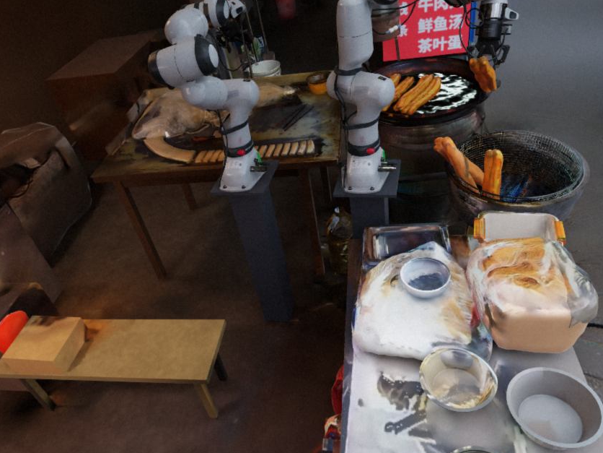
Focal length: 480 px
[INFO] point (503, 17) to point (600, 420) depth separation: 0.53 m
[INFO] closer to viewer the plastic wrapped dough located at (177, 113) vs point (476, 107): Point (476, 107)
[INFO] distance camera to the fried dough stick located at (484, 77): 1.71 m
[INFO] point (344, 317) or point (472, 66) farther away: Point (344, 317)
